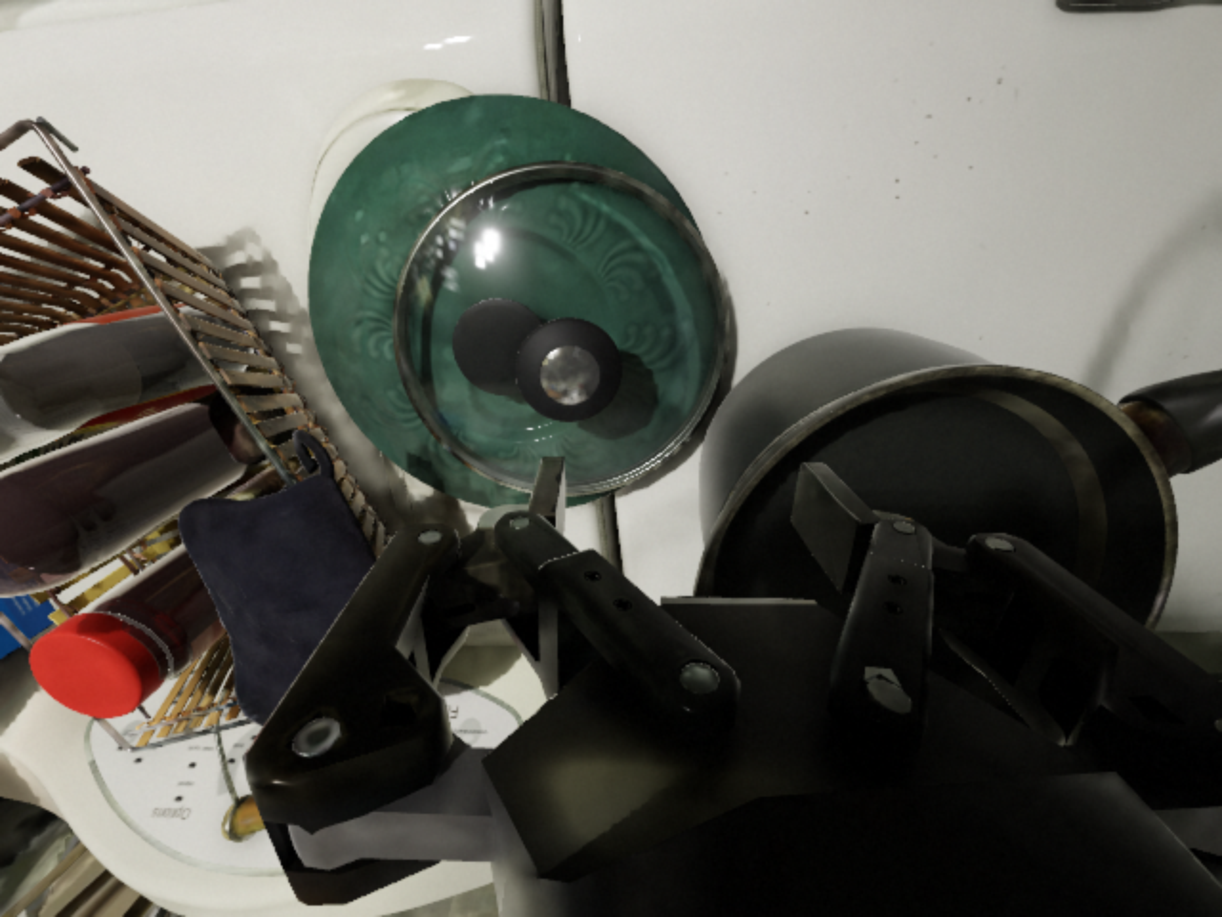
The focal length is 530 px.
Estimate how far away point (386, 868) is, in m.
0.073
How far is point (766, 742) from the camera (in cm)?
7.2
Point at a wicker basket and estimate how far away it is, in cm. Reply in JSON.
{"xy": [138, 264], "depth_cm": 24.1}
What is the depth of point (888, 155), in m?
0.283
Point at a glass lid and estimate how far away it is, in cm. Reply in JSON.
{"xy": [552, 346], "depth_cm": 25.4}
